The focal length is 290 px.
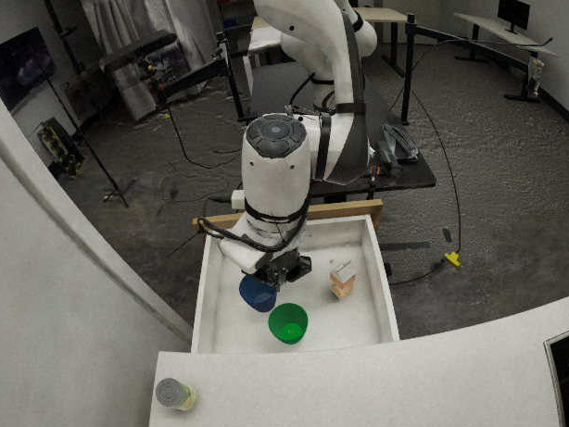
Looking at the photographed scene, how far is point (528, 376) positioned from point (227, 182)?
2.00 m

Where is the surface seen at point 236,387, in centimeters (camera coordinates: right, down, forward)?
(-6.9, 26.4, 38.0)

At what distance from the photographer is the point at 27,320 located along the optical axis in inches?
9.25

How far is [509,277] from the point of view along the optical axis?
1.29 metres

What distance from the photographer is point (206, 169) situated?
2.20 meters

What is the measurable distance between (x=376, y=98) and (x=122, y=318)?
125.1cm

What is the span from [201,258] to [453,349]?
1470 millimetres

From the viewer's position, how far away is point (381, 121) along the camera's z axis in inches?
41.62

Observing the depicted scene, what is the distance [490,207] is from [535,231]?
1.243 ft

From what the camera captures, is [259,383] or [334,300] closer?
[259,383]

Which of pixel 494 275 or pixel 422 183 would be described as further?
pixel 494 275

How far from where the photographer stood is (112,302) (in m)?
0.42

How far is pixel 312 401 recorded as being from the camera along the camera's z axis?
35.7 cm

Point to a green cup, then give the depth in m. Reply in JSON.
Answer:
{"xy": [289, 320], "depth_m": 0.598}

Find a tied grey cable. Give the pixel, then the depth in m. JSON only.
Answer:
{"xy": [392, 146], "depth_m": 0.928}

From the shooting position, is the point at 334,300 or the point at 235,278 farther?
the point at 235,278

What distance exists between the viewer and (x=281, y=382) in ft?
1.25

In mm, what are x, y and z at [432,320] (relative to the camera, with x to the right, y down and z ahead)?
(730, 508, 1223)

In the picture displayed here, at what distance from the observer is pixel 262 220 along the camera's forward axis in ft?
1.22
